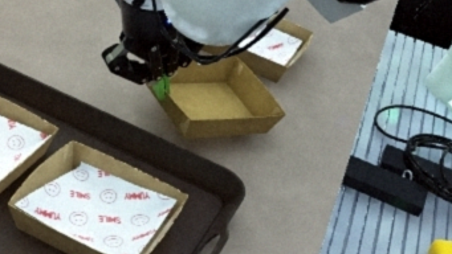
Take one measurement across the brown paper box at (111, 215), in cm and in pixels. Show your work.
True size ≈ 14.7 cm
Edges: (30, 175), (160, 240)
Size in the image = sqrt((160 - 30)^2 + (240 - 175)^2) = 145 px
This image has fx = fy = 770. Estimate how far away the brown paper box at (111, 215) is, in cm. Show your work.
Depth = focal length * true size / size in the image = 770 * 14.7 / 145 = 78.1 cm
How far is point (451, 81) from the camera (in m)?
1.393
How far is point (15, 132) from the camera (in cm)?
84.4
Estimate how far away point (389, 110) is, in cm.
136.9
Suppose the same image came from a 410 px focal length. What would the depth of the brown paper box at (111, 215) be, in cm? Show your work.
Depth = focal length * true size / size in the image = 410 * 14.7 / 145 = 41.6 cm
